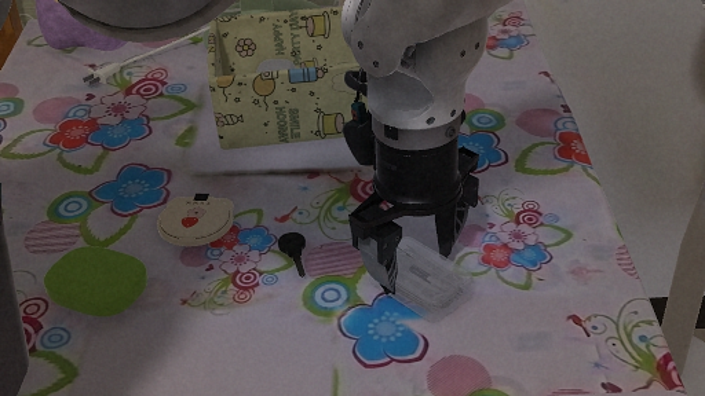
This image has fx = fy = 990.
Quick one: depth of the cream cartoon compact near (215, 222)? 101.9 cm
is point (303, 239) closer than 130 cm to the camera yes
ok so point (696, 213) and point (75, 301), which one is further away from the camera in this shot point (696, 213)
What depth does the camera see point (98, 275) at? 93.9 cm
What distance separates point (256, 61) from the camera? 124.8 cm
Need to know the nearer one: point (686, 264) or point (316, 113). point (316, 113)
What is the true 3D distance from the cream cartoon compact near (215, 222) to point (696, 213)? 87.1 cm
